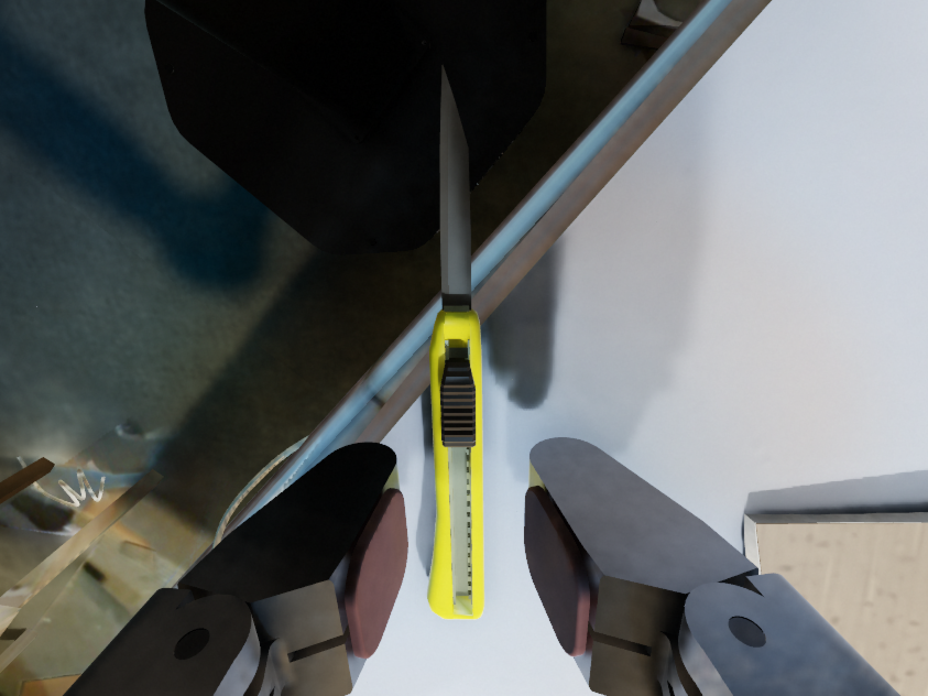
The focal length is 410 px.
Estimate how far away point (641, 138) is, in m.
0.115
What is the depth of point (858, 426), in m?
0.138
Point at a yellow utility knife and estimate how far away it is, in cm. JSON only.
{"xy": [462, 547], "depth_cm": 14.6}
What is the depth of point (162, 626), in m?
0.069
